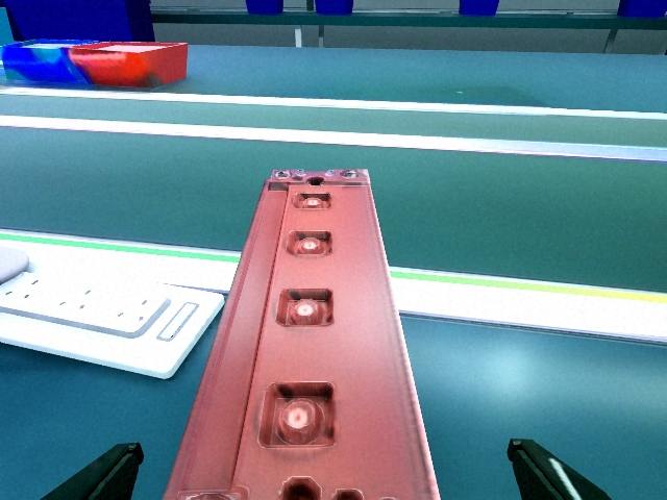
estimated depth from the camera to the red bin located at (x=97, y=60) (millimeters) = 667
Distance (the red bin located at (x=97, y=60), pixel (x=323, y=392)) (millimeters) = 781
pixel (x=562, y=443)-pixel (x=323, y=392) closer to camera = pixel (x=323, y=392)
